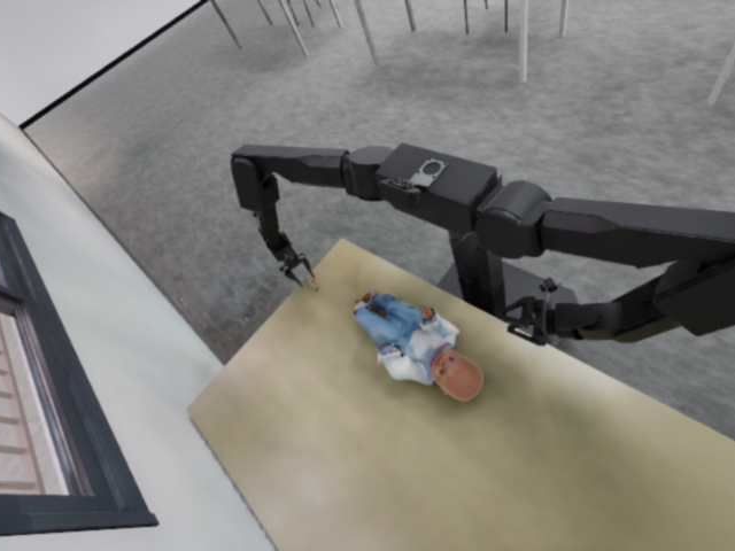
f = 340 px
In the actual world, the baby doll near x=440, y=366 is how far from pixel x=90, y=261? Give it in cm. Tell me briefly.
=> About 214 cm.
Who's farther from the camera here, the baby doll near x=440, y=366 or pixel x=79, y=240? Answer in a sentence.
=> I think pixel x=79, y=240.
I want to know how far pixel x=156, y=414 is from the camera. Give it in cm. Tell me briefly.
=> Depth: 107 cm.
